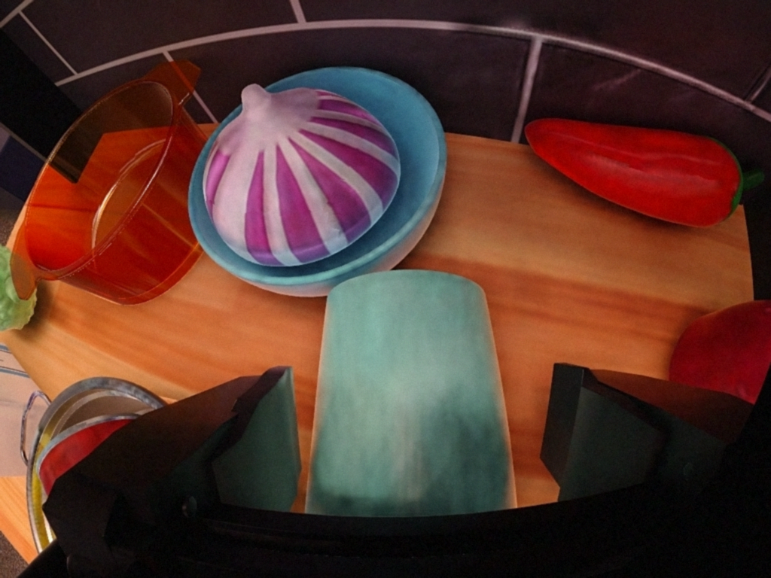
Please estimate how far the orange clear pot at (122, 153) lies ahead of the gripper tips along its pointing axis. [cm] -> About 7.4 centimeters
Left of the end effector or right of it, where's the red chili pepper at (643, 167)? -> Right
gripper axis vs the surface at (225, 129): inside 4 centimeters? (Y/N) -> N
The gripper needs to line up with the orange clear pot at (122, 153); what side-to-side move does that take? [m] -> Left 0.130 meters
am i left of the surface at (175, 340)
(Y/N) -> N
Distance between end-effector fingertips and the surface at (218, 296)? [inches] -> About 3.3 inches
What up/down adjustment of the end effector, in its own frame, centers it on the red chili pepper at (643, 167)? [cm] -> Up 5.9 centimeters
